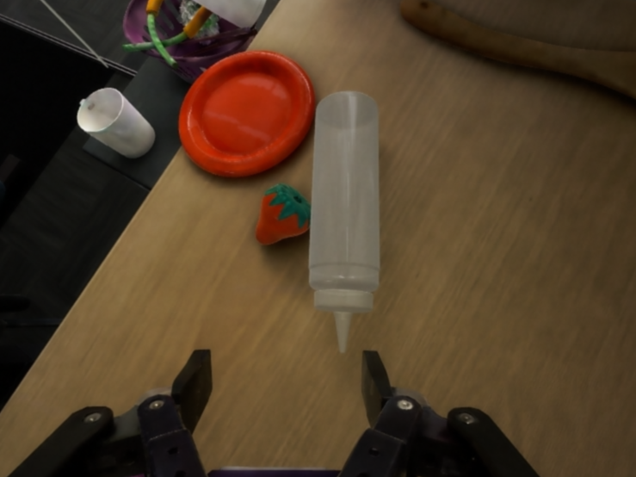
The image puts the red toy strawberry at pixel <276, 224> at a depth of 266 mm.
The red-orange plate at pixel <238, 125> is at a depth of 338 mm.
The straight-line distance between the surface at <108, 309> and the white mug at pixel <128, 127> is 314 mm.
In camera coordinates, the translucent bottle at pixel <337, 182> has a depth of 253 mm.
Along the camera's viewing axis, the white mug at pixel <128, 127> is 510 mm out.
